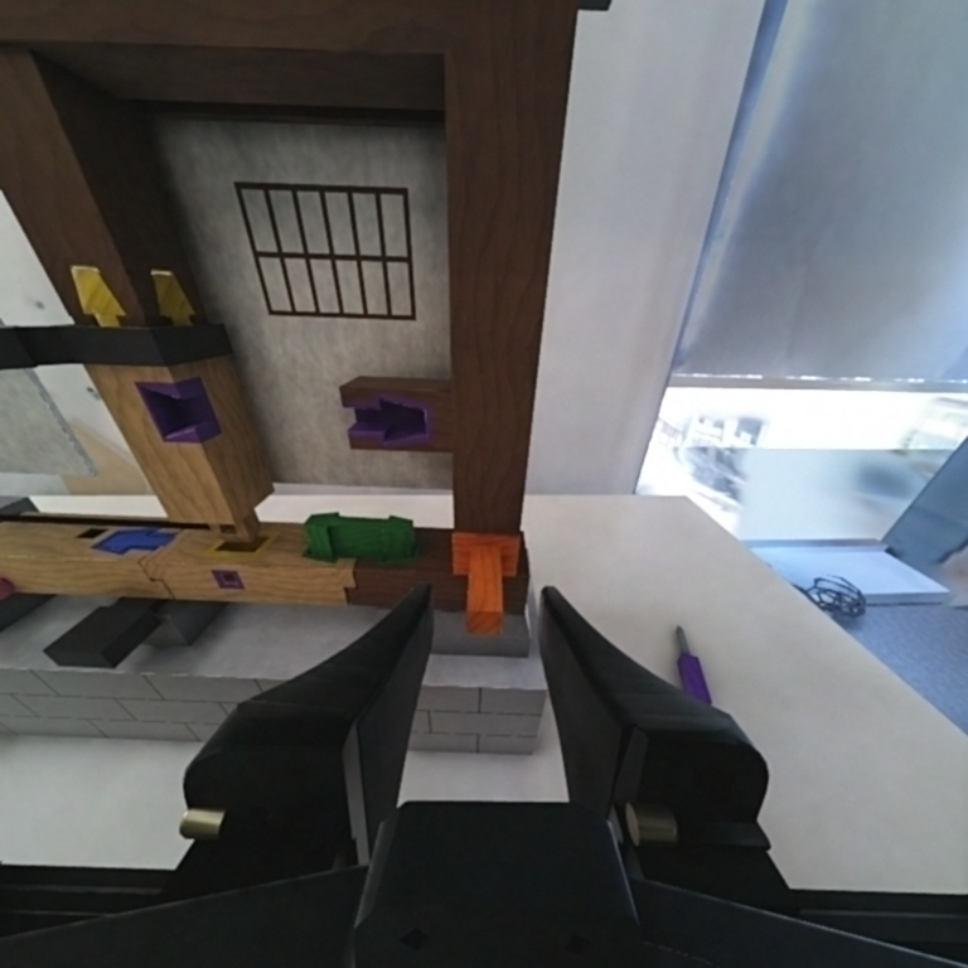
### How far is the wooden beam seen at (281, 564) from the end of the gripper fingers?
107 millimetres

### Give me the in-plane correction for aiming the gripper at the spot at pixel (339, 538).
74 millimetres left, then 8 millimetres up

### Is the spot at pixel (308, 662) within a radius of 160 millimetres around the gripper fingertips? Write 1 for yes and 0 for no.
1

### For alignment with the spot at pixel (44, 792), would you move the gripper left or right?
Left

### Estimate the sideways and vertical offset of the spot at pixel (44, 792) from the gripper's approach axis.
248 millimetres left, then 138 millimetres down

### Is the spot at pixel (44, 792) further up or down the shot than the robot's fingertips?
Down

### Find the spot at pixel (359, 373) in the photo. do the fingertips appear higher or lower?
Lower

